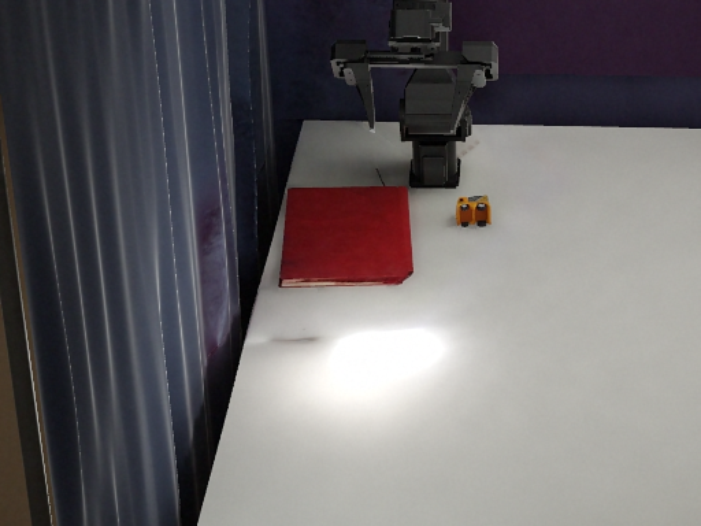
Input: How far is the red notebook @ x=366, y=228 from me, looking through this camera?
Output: 3.17 meters
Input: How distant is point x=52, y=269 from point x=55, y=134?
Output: 0.12 meters
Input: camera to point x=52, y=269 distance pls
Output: 2.15 meters
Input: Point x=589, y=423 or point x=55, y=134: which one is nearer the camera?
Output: point x=55, y=134
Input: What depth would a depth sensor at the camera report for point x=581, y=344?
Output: 2.96 meters
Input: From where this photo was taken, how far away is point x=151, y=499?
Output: 2.65 meters
